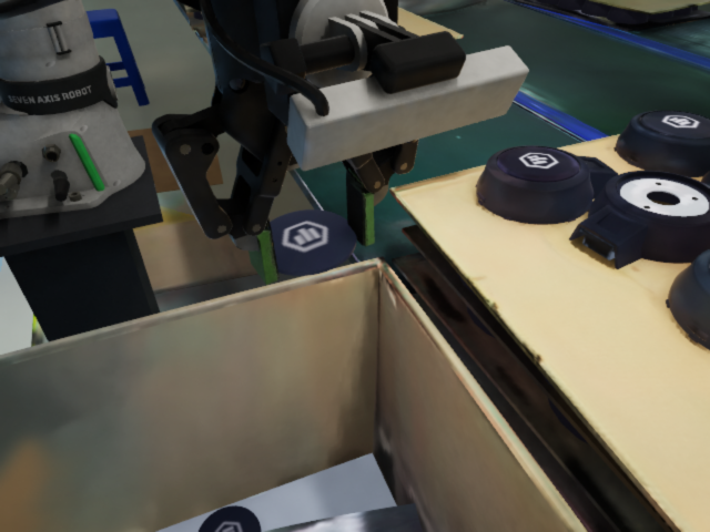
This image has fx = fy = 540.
Prompt: Which one is deeper in the image, the dark round casing at pixel [519, 163] or the dark cap at pixel [303, 249]?
Response: dark round casing

Prompt: Does the spot at [57, 145] fall at a range of less than 90 centimeters from the camera? (yes/no)
Response: yes

Prompt: Which is closer: the spot at [357, 11], the dark housing at pixel [610, 222]?
Response: spot at [357, 11]

Prompt: Camera-to-spot at [112, 159] range? (Unit: centimeters)
Response: 65.7

Prompt: which is deeper the spot at [41, 1] or the spot at [561, 145]
Response: spot at [561, 145]

Prompt: Is the spot at [682, 433] less than 20 centimeters from the camera? (yes/no)
Response: no

